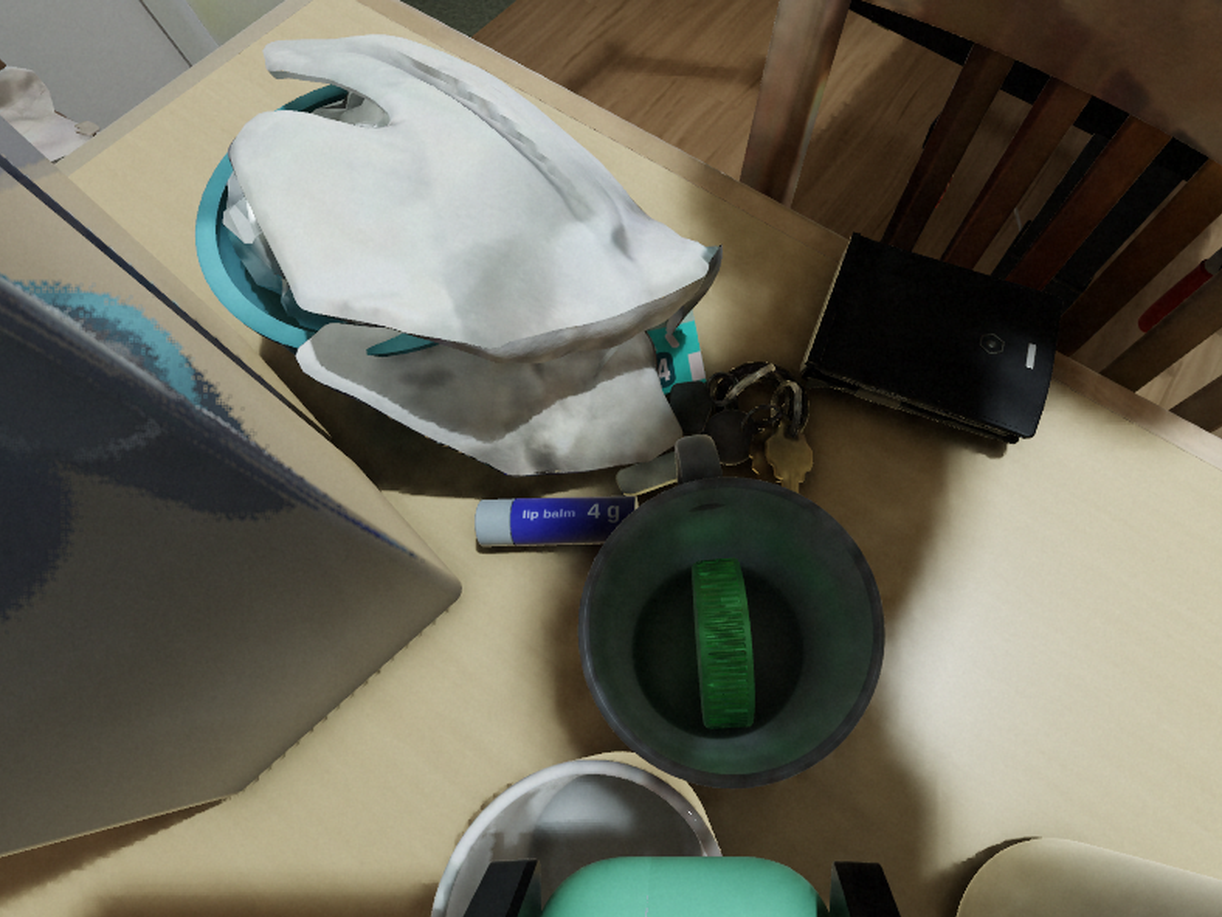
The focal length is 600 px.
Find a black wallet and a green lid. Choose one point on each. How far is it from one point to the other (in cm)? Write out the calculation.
Black wallet: at (920, 337), depth ≈ 28.3 cm
Green lid: at (715, 689), depth ≈ 19.4 cm
Offset in the image plane ≈ 16.8 cm
Depth offset = 28.3 − 19.4 = 8.9 cm
Distance = √(offset in the image plane² + depth offset²) = √(16.8² + 8.9²) = 19.0 cm
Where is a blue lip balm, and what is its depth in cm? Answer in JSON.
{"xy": [579, 515], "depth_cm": 25.2}
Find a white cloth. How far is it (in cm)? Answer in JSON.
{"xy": [419, 194], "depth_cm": 18.6}
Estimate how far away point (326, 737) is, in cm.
24.1
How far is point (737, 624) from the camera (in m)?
0.195
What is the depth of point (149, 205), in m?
0.327
